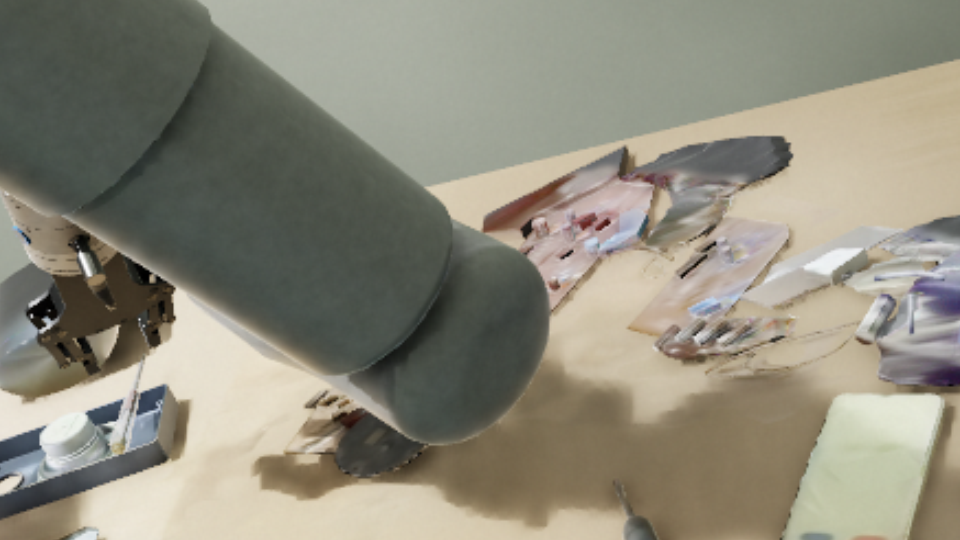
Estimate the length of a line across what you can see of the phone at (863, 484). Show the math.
Actual size ≈ 7.4 cm
Endpoints: (806, 469), (921, 500)
Size in the image = √((921 − 806)² + (500 − 469)²) = 119 px
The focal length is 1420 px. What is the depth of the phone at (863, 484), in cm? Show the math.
Depth = focal length × actual size / size in the image = 1420 × 7.4 / 119 = 88.3 cm
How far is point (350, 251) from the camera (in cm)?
50.8
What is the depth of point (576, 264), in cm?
114.2
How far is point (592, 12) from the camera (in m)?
1.788
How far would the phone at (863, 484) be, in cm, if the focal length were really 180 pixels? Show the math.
Depth = focal length × actual size / size in the image = 180 × 7.4 / 119 = 11.2 cm
